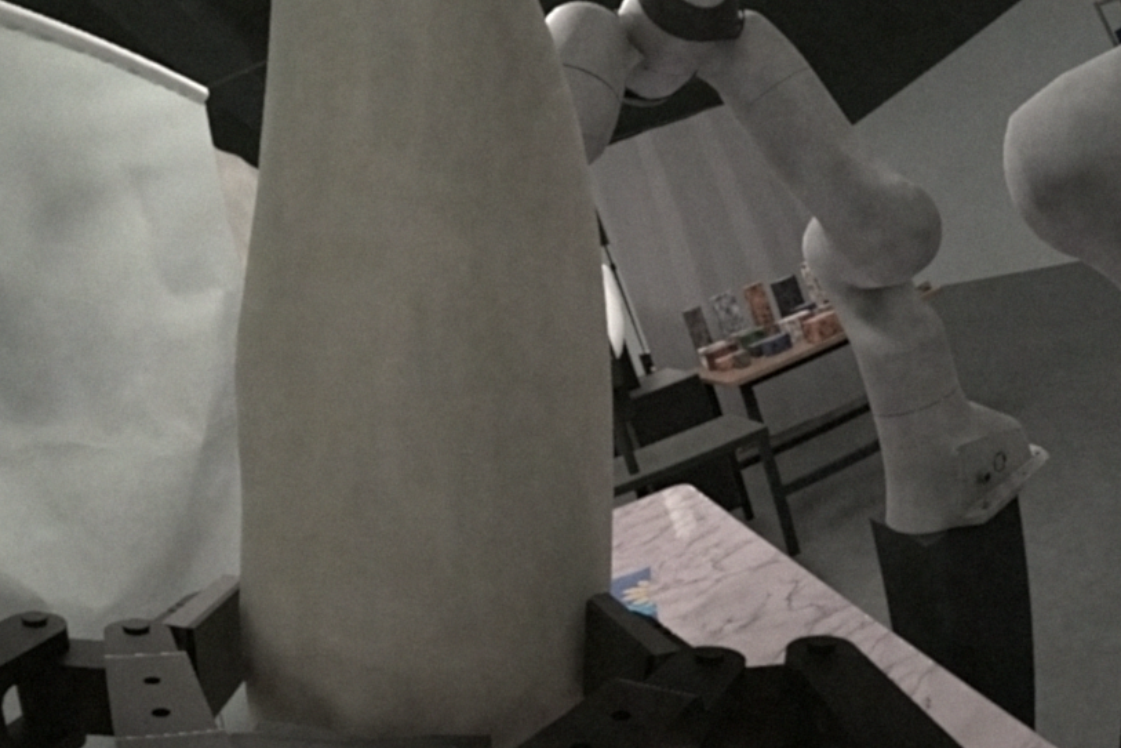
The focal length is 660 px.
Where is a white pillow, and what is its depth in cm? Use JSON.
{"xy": [469, 307], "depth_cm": 10.8}
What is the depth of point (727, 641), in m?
0.57
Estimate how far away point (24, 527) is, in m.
0.61
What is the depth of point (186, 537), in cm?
85.5
